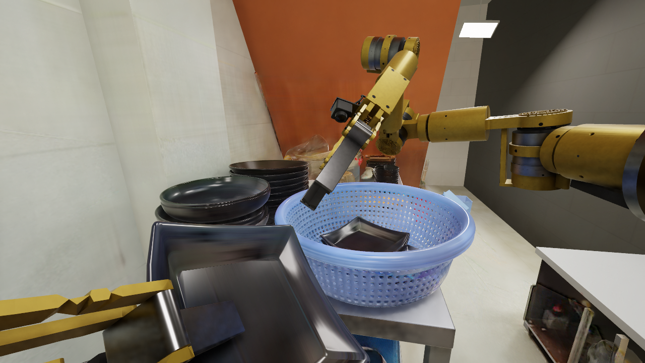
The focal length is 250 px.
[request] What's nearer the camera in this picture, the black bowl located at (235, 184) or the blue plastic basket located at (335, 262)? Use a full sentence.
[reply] In the depth comparison of the black bowl located at (235, 184) and the blue plastic basket located at (335, 262), the closer one is the blue plastic basket.
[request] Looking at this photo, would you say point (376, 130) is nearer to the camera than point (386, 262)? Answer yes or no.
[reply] Yes.
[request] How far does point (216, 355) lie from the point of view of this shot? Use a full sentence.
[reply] By my estimate, point (216, 355) is 149 mm from the camera.
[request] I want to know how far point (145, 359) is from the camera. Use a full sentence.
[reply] Point (145, 359) appears at a camera distance of 89 mm.
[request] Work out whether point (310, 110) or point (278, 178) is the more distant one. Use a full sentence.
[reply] Of the pair point (310, 110) and point (278, 178), the one farther out is point (310, 110).
